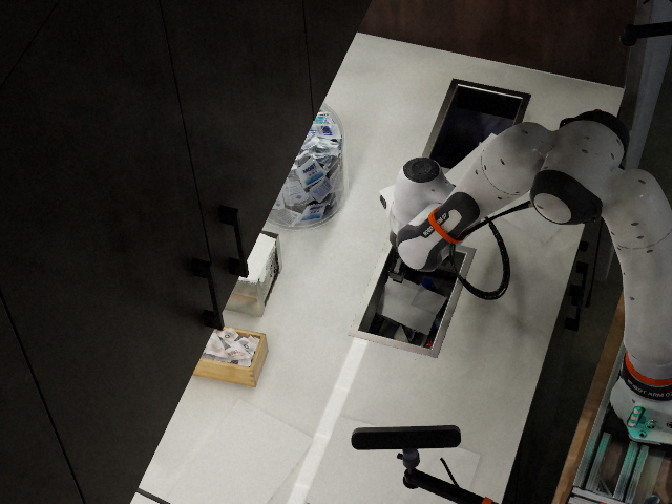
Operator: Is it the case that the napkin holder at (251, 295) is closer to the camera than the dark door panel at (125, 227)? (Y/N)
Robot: N
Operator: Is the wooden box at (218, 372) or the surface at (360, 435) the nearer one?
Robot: The surface at (360, 435)
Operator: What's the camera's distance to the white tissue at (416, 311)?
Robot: 2.98 m
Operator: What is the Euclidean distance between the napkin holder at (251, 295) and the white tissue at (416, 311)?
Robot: 0.38 m
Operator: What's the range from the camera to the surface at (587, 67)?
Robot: 3.21 m
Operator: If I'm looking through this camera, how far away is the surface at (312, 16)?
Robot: 2.22 m
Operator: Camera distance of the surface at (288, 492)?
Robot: 2.62 m
